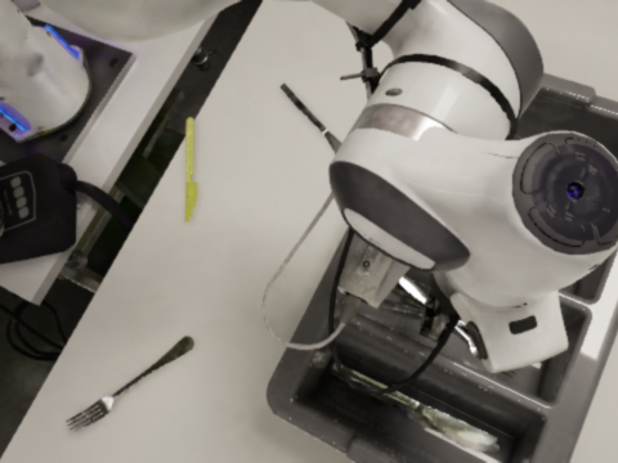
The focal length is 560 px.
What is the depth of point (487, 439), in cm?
68.1
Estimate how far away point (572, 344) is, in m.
0.63
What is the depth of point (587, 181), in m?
0.30
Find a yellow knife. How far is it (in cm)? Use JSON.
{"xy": [191, 202], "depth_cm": 87.2}
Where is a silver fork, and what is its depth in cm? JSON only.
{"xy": [188, 345], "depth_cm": 79.9}
